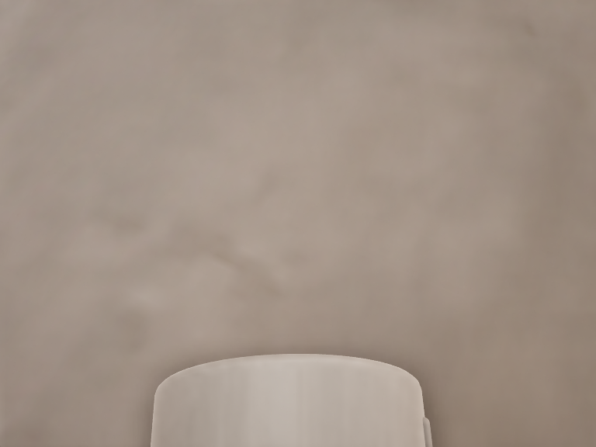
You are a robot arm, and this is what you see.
depth at pixel x=590, y=19: 17 cm
pixel x=71, y=386 distance from viewpoint: 12 cm
pixel x=292, y=193 distance from viewpoint: 14 cm
depth of pixel x=1, y=433: 12 cm
measured depth of pixel x=95, y=396: 12 cm
